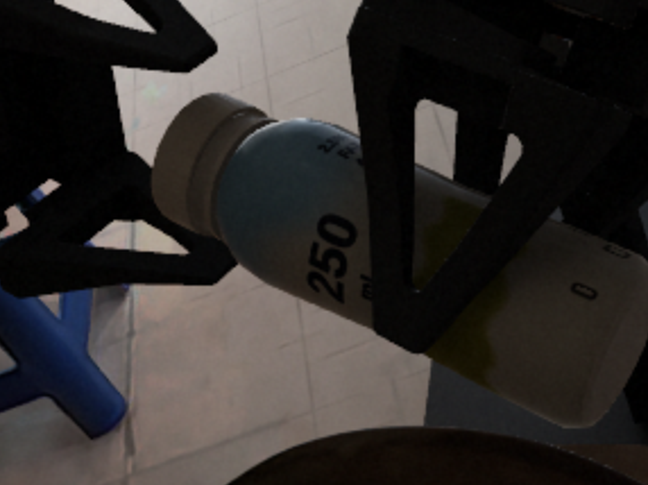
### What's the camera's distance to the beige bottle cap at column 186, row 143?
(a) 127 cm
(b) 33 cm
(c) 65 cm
(b)

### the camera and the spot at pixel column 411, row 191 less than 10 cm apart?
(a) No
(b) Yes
(a)

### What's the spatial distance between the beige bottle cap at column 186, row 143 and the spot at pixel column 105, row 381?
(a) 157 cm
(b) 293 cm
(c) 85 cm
(a)

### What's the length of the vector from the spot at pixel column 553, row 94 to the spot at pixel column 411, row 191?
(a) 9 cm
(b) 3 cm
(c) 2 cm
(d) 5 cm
(d)

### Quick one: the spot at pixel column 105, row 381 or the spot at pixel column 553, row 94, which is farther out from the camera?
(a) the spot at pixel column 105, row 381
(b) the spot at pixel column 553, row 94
(a)

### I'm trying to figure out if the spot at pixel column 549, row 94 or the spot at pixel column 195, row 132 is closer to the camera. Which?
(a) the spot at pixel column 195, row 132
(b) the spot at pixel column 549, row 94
(b)

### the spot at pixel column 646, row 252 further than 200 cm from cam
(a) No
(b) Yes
(a)

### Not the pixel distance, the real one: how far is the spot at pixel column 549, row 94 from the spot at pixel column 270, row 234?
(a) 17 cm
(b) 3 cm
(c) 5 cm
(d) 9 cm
(d)

